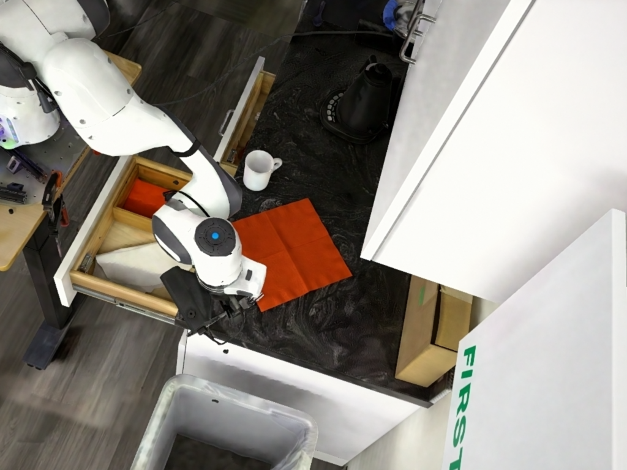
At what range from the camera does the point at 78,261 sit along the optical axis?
1.507 meters

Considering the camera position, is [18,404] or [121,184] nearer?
[121,184]

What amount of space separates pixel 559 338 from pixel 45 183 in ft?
3.985

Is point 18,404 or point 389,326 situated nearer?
point 389,326

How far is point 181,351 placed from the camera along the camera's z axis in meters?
1.643

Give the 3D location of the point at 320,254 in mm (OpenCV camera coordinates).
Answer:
(17, 48, 1571)

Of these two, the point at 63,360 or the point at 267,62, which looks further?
the point at 267,62

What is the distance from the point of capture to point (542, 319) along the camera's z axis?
74.1 centimetres

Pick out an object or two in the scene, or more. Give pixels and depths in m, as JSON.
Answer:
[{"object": "wooden box", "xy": [166, 179], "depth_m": 1.715}, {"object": "white mug", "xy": [255, 167], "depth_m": 1.643}, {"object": "black gooseneck kettle", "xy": [364, 106], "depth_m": 1.683}, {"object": "white cabinet", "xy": [414, 144], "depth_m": 0.888}]

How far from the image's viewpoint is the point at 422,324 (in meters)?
1.371

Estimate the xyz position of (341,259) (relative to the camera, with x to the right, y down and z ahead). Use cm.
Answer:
(7.1, 6.2, 157.5)

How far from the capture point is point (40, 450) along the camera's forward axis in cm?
200.5

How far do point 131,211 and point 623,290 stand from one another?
4.361ft

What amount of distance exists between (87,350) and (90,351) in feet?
0.041

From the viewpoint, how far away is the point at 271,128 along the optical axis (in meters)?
1.742

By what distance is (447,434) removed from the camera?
3.018 ft

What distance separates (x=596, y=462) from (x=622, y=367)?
8.8cm

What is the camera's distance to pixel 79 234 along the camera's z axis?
59.78 inches
